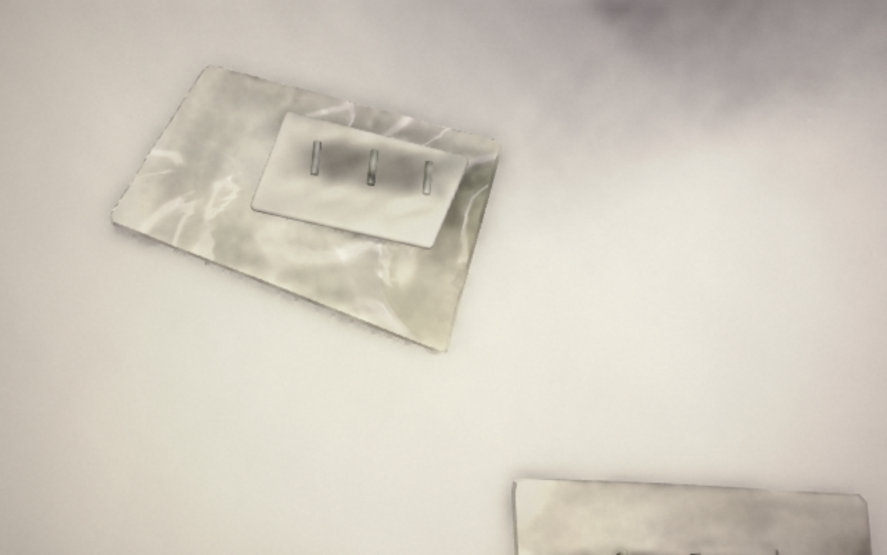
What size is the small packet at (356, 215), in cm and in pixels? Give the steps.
Physical span ≈ 12.5 cm
Endpoints: (145, 158), (474, 248)
Span in pixels = √((474 − 145)² + (248 − 158)²) = 341 px
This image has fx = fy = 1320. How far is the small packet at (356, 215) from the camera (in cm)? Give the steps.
Distance = focal length × physical span / span in pixels = 1320 × 12.5 / 341 = 48.4 cm
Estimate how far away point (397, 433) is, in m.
0.461
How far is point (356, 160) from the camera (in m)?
0.482
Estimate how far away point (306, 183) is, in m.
0.480
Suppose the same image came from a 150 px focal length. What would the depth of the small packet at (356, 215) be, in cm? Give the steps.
Distance = focal length × physical span / span in pixels = 150 × 12.5 / 341 = 5.5 cm
